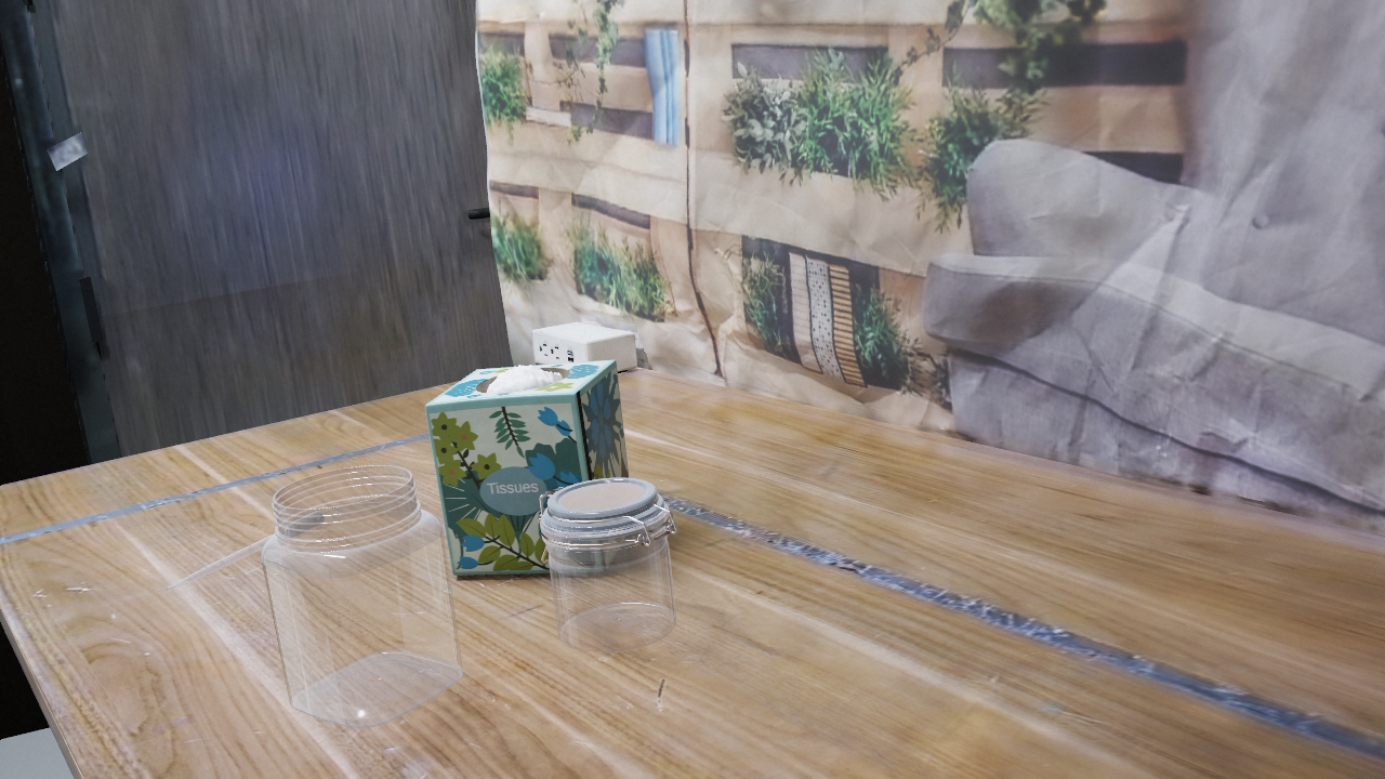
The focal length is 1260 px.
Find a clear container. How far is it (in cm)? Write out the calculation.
Location: (595, 603)
Endpoints: (604, 478), (618, 652)
Span in the image = √((618 - 604)² + (652 - 478)²) = 175 px
Physical span ≈ 11.2 cm
Distance from the camera = focal length × physical span / span in the image = 1260 × 11.2 / 175 = 80.6 cm
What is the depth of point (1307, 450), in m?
0.861
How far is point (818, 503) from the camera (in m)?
0.997
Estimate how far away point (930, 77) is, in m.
1.036
